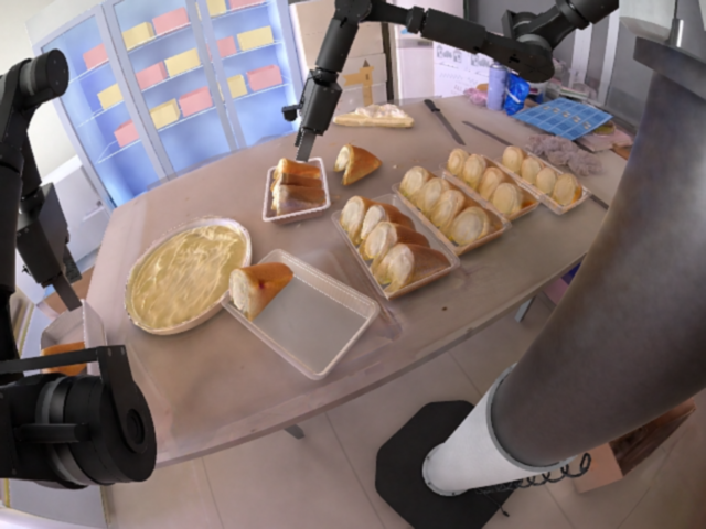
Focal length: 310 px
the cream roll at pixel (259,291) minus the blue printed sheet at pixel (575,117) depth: -0.325 m.
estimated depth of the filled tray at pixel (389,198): 0.561 m.
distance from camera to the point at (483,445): 0.371 m.
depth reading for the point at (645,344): 0.118 m.
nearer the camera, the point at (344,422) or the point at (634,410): The point at (634,410).
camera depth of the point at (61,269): 0.258 m.
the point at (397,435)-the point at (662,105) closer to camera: The point at (662,105).
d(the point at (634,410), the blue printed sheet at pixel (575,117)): 0.994 m.
